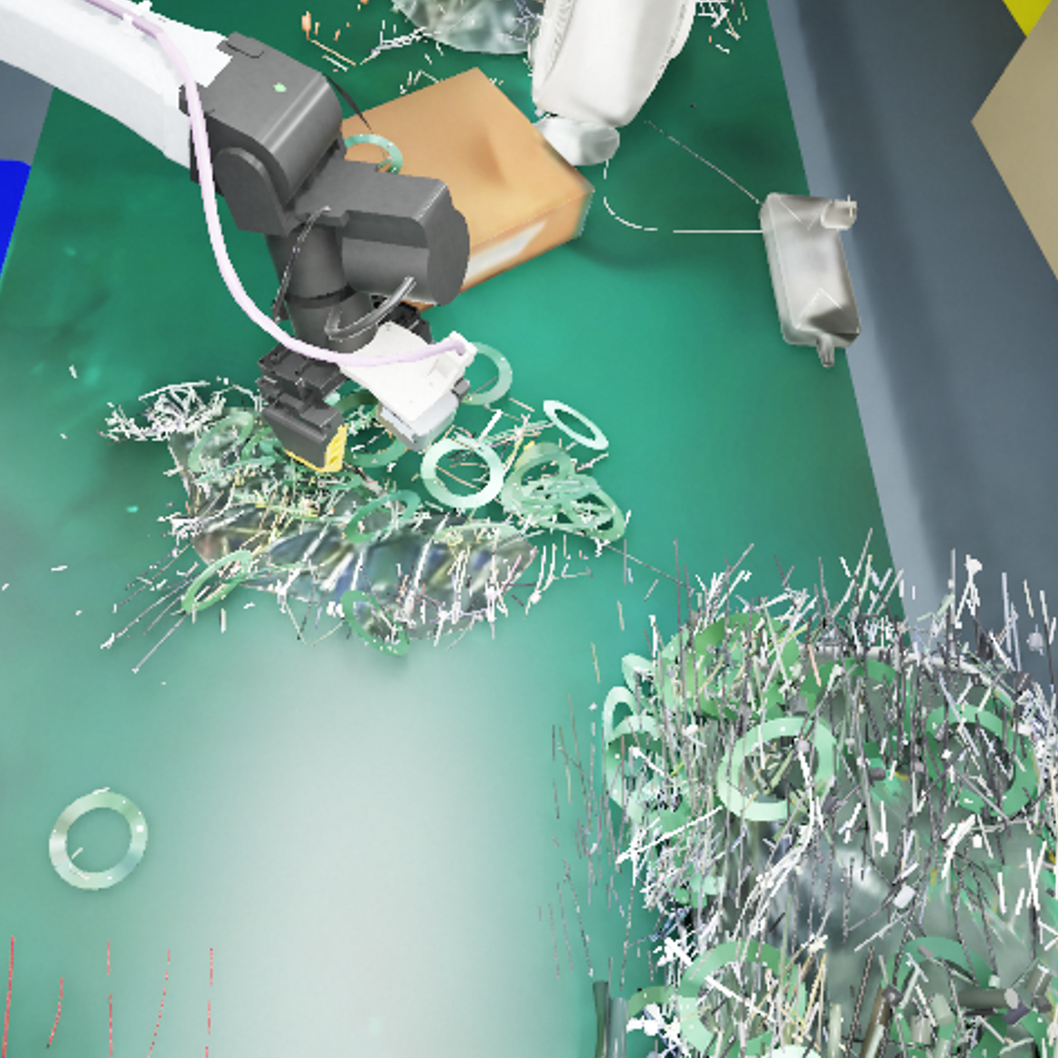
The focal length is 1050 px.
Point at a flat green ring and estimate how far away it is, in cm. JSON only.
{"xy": [495, 461], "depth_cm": 86.7}
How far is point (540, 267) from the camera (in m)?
1.052
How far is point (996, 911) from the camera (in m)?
0.583
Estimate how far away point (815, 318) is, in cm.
101.3
